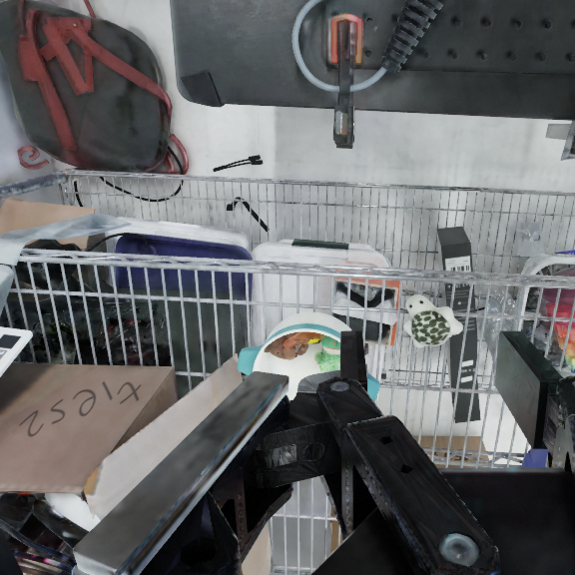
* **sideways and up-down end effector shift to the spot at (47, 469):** left by 30.8 centimetres, down by 22.1 centimetres
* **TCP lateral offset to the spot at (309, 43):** left by 6.2 centimetres
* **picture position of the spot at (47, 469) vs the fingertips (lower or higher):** lower
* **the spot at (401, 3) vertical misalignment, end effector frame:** up by 18.4 centimetres
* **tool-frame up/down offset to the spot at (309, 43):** up by 15.6 centimetres
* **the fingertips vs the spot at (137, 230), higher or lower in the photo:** lower
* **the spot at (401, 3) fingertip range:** 36.1 centimetres
